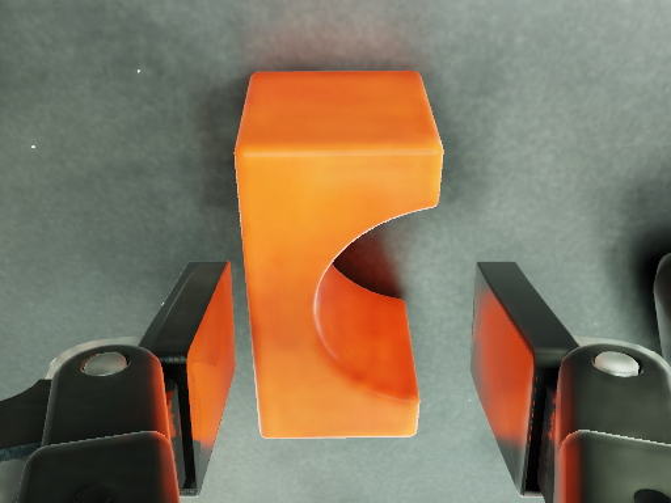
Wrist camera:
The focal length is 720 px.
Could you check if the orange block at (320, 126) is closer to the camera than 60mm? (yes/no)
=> No
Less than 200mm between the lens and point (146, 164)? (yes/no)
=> Yes
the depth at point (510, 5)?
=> Roughly 118mm
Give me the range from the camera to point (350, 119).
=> Roughly 106mm
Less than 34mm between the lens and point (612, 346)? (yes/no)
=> No
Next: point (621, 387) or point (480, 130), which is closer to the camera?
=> Point (621, 387)
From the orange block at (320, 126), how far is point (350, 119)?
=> Roughly 5mm
